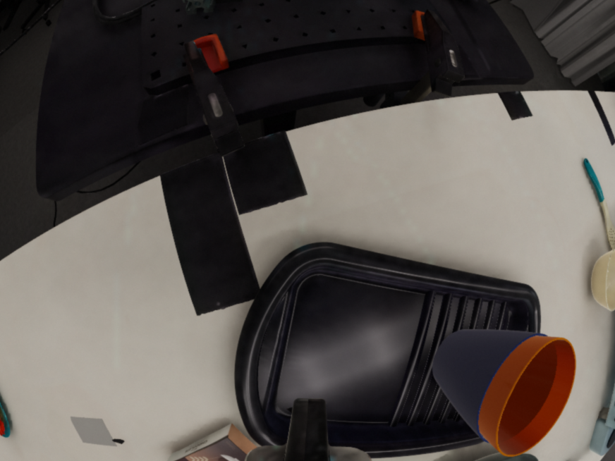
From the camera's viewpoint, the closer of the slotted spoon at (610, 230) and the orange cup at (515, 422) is the orange cup.
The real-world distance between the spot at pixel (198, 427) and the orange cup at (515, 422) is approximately 24 centimeters.
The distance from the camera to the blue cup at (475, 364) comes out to 13 centimeters.
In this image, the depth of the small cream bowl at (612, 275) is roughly 21 centimeters.
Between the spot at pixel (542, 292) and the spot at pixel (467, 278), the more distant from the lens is the spot at pixel (542, 292).
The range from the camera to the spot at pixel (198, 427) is 17 centimeters.
